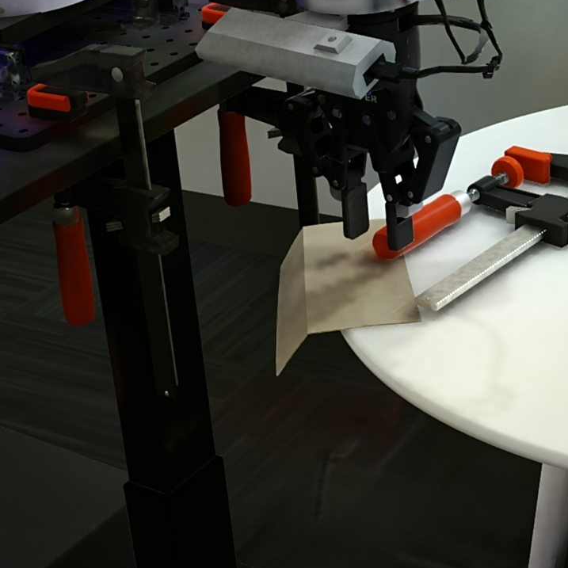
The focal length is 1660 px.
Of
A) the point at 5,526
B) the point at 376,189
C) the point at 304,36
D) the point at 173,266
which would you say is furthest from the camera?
the point at 5,526

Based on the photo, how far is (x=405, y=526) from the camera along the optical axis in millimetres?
2160

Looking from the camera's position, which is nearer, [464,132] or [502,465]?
[502,465]

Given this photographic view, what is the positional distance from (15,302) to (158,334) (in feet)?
5.259

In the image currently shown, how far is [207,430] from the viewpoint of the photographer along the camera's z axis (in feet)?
4.951

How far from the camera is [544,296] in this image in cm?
111.6

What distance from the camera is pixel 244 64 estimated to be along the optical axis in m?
1.050

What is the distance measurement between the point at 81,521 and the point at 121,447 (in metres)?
0.540

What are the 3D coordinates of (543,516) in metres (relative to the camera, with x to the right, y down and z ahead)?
(0.308, 0.276, 1.967)

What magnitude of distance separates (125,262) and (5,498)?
61.9 centimetres

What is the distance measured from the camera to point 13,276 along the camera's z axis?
293.8 cm

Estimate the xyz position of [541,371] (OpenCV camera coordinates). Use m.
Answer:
(0.160, 0.055, 1.029)

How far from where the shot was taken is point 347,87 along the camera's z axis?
3.273ft

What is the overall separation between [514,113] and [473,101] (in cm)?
7.1

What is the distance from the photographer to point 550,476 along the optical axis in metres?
1.930

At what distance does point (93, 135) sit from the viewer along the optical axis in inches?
48.36

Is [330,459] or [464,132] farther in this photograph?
[464,132]
